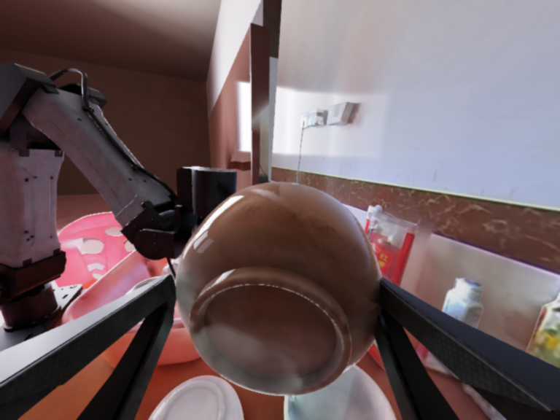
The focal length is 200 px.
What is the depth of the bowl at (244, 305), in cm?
8.9
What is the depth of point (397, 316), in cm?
7.2
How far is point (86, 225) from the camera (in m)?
0.857
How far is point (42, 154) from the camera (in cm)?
28.7
